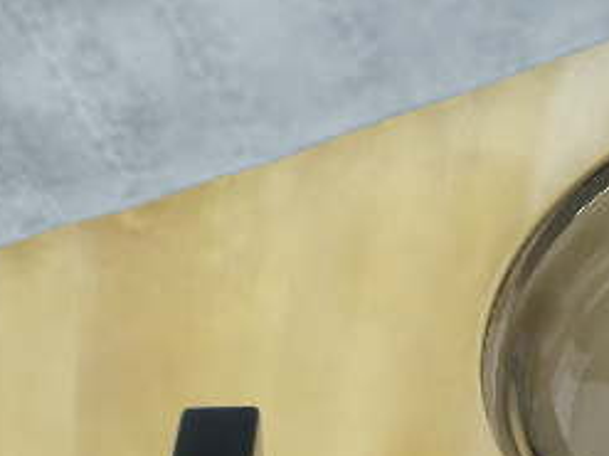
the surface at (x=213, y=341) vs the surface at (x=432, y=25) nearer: the surface at (x=432, y=25)
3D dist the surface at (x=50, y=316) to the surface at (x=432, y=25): 3.5 in
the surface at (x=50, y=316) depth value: 11.9 in
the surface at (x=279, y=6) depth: 9.8 in
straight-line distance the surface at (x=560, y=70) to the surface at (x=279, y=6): 1.7 in
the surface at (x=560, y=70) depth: 10.4 in
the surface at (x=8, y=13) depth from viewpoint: 10.0 in
